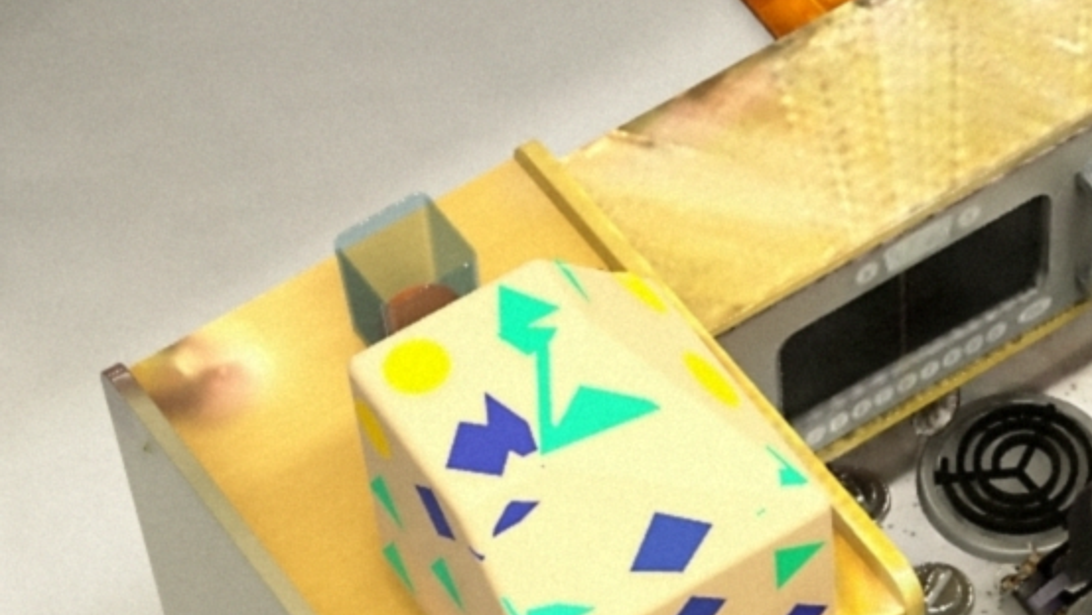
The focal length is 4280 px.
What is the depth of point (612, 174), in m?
2.45
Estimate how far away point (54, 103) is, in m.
3.80
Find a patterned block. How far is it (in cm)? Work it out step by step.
Pixel: (617, 432)
Endpoints: (427, 614), (737, 382)
Size in the image = √((737 − 427)² + (614 − 382)²) = 387 px
Actual size ≈ 20.5 cm
Depth = focal length × actual size / size in the image = 4280 × 20.5 / 387 = 226.7 cm
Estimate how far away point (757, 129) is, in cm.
246.9
